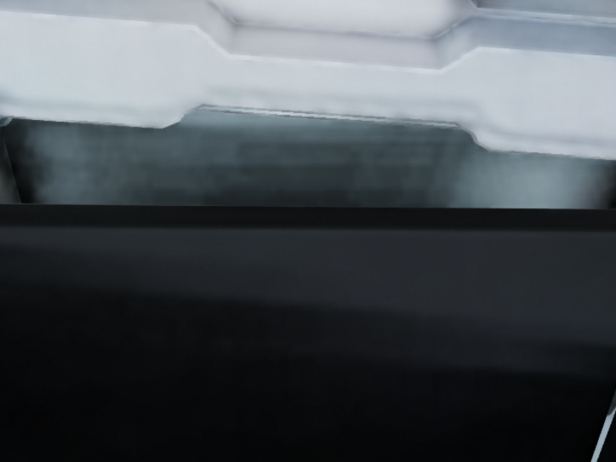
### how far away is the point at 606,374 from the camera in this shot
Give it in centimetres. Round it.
9

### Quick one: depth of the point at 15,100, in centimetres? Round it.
8

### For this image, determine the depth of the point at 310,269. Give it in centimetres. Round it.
8

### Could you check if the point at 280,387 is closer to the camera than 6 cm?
nope

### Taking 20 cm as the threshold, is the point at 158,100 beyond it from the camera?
nope

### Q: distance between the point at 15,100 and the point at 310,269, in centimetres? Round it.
4

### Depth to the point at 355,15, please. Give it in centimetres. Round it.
8

